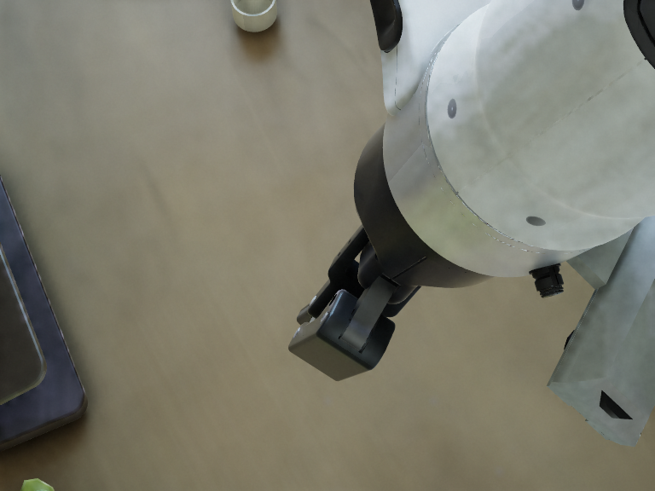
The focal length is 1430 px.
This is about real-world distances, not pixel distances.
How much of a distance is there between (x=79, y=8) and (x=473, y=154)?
0.455 metres

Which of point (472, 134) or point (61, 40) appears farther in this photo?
point (61, 40)

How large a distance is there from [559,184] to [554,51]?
4.8cm

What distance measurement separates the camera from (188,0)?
0.842 metres

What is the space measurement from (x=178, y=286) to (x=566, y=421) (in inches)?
8.61

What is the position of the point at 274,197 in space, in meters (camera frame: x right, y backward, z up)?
(-0.030, -0.794, 0.027)

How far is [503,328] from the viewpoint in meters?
0.763

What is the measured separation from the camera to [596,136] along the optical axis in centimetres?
38.2

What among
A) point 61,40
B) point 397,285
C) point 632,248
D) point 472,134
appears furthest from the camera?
point 61,40

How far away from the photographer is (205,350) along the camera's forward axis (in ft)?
2.496

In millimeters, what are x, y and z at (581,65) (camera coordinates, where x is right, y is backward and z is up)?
(66, -371, 47)

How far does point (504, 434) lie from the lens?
2.433 ft

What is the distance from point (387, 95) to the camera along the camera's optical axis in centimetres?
49.9

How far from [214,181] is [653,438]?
27.5 centimetres

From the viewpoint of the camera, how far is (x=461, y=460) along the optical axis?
737 millimetres

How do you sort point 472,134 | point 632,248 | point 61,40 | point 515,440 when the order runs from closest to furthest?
point 472,134, point 632,248, point 515,440, point 61,40

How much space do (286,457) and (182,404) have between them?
2.45 inches

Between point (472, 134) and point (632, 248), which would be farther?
point (632, 248)

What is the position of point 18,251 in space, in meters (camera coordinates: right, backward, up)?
(-0.166, -0.769, -0.003)

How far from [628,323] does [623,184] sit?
126 millimetres

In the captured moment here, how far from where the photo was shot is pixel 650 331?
1.693 ft

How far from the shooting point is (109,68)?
82.6cm

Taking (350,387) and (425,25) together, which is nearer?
(425,25)
